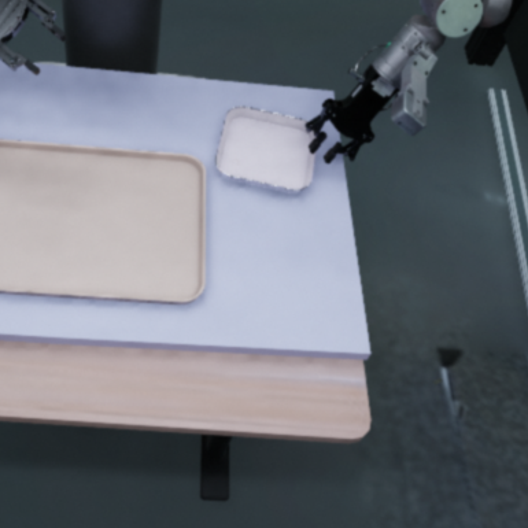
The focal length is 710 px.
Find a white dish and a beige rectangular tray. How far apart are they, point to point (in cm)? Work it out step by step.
White dish: pixel (251, 161), depth ≈ 109.8 cm
Beige rectangular tray: pixel (104, 203), depth ≈ 102.7 cm
Difference in the image plane ≈ 23.1 cm
Depth difference = 109.8 - 102.7 = 7.1 cm
Straight-line distance = √(difference in the image plane² + depth difference²) = √(23.1² + 7.1²) = 24.2 cm
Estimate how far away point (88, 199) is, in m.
1.03
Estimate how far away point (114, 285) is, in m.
0.96
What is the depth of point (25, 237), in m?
0.98
